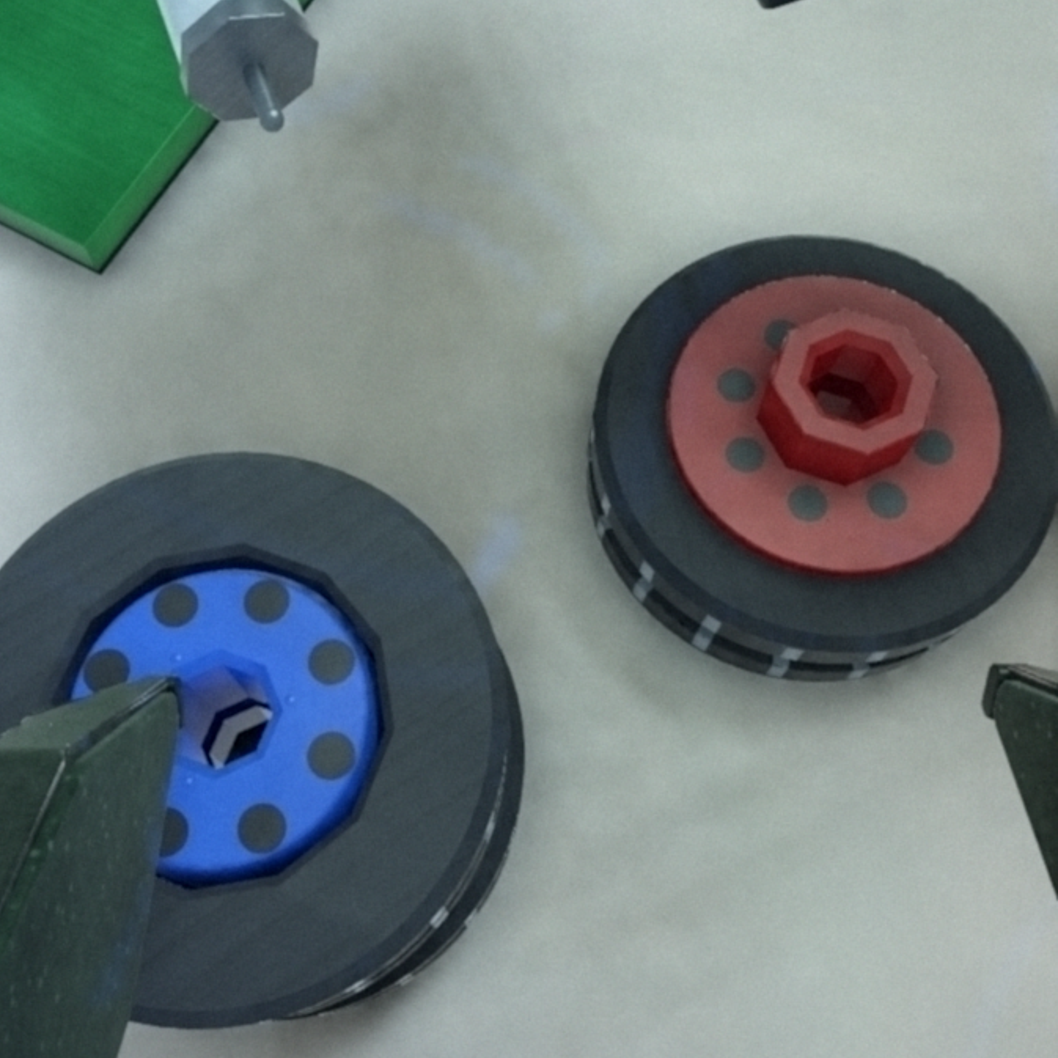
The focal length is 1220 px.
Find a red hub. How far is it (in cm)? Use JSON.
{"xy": [895, 406], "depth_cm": 17.3}
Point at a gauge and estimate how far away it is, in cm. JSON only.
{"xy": [255, 71], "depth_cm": 15.4}
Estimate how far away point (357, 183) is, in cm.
23.4
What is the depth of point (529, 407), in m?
0.22
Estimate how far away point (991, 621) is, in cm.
19.9
